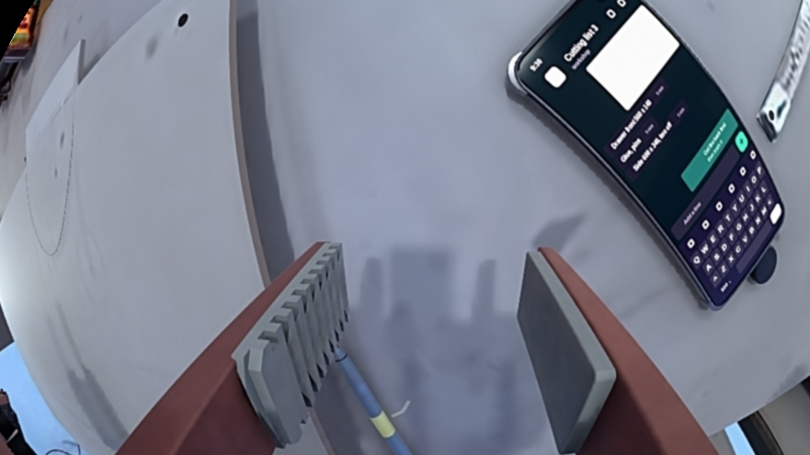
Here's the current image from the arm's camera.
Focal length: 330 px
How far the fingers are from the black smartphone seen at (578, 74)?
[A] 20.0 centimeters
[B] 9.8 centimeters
B
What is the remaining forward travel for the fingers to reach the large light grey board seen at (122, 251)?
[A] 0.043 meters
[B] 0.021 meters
A
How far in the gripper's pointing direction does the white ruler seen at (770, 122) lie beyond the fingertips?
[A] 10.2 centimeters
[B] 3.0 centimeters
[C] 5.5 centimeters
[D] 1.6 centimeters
C
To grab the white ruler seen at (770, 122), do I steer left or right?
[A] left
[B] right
B
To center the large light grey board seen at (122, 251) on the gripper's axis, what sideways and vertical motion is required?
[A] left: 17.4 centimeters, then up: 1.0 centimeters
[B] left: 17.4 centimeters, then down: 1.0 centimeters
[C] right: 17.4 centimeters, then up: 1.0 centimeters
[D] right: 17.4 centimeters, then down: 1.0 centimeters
B
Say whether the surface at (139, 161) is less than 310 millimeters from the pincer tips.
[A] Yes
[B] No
A
